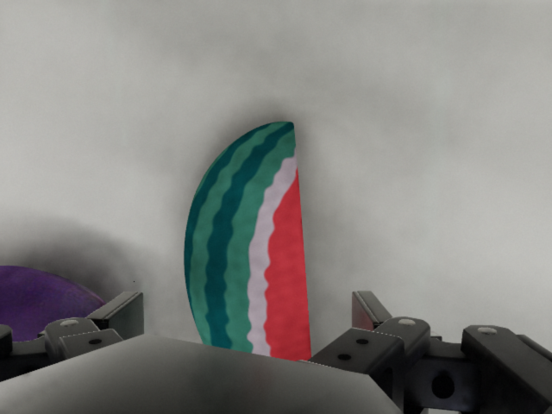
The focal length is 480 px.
Prompt: What's the camera depth reading for the point at x=366, y=33?
[A] 10.5 cm
[B] 19.1 cm
Response: B

Prompt: At what distance from the camera does the toy watermelon slice located at x=262, y=277 appear?
[A] 17.9 cm
[B] 12.6 cm
Response: A

Prompt: How far does the camera sit from the point at x=285, y=142?
[A] 4.1 cm
[B] 38.5 cm
[C] 18.2 cm
[D] 8.6 cm
Response: C

Prompt: What's the z-distance of the point at x=97, y=78 from the camera?
[A] 10.4 cm
[B] 5.5 cm
[C] 19.6 cm
[D] 2.9 cm
Response: C

Prompt: Which one's further back, the point at x=237, y=59 or the point at x=531, y=343?
[A] the point at x=237, y=59
[B] the point at x=531, y=343
Response: A

Prompt: Looking at this photo, what's the depth of the point at x=495, y=252?
[A] 97.3 cm
[B] 10.5 cm
[C] 46.4 cm
[D] 22.1 cm
Response: D

Prompt: Is the point at x=90, y=75 less than 48 cm from the camera?
[A] Yes
[B] No
Response: A

